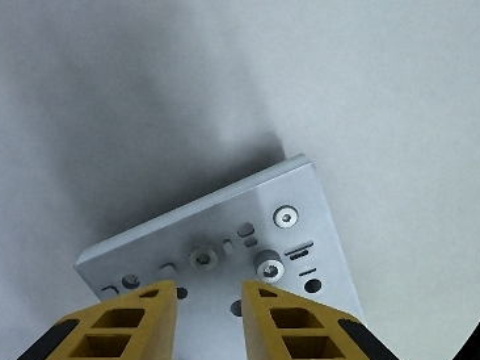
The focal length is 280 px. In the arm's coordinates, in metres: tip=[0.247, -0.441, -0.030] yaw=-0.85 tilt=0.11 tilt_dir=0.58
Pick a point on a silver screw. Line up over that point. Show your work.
Silver screw: at (280, 217)
Going straight down, the gripper lands at: (207, 254)
Error right in the image ≈ 0.031 m
Error up in the image ≈ 0.015 m
Image right, in the arm's axes = (cos(yaw), sin(yaw)) = (cos(-0.85), sin(-0.85)) = (0.660, -0.751)
Image up, in the arm's axes = (-sin(yaw), cos(yaw)) = (0.751, 0.660)
Move = error right × image right + error up × image up = 0.031 × (0.660, -0.751) + 0.015 × (0.751, 0.660) = (0.032, -0.013) m
Target = tip + move = (0.247, -0.441) + (0.032, -0.013) = (0.279, -0.454) m
Distance to move = √(0.032² + (-0.013)²) = 0.035 m
Already lined up (within 0.02 m)? 0.035 ≥ 0.02, so no
